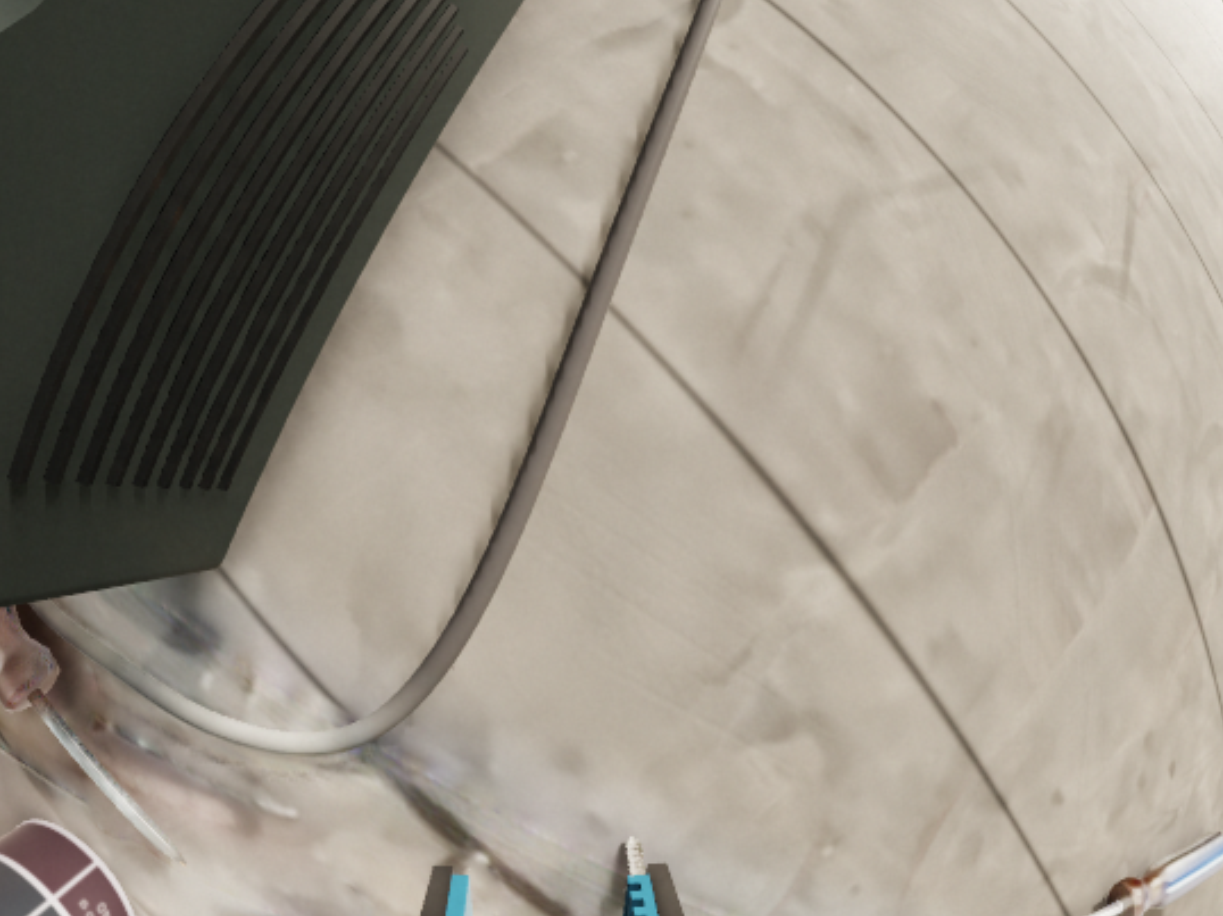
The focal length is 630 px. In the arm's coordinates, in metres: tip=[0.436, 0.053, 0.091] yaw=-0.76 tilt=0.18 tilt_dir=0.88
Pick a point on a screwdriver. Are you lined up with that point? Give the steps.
Screwdriver: pixel (30, 685)
Spot straight below the gripper: (548, 812)
Offset right in the picture ≈ -0.133 m
Offset up in the picture ≈ 0.027 m
Picture right, in the arm's axes = (cos(yaw), sin(yaw)) = (cos(-0.76), sin(-0.76)) = (0.725, -0.689)
Picture up, in the arm's axes = (-sin(yaw), cos(yaw)) = (0.689, 0.725)
Move = offset right * picture right + offset up * picture up = -0.133 * (0.725, -0.689) + 0.027 * (0.689, 0.725) = (-0.078, 0.111) m
Goal = tip + move = (0.436, 0.053) + (-0.078, 0.111) = (0.358, 0.164) m
Distance to move = sqrt((-0.078)^2 + 0.111^2) = 0.136 m
Lined up (within 0.02 m)? 0.136 >= 0.02, so no
